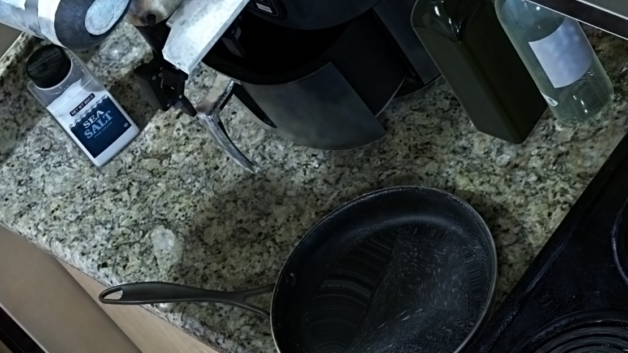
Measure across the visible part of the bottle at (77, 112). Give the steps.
Real span ≈ 7.4 cm
Edge pixels: (61, 127), (106, 88)
Span in the image = √((106 - 61)² + (127 - 88)²) = 60 px
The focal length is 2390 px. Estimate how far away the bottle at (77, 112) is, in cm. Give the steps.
Depth = focal length × real span / span in the image = 2390 × 7.4 / 60 = 294.8 cm
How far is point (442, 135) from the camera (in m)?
2.820
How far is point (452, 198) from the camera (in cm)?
270.3
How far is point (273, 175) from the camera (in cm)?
289.7
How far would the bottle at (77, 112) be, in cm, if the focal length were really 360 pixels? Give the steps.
Depth = focal length × real span / span in the image = 360 × 7.4 / 60 = 44.4 cm
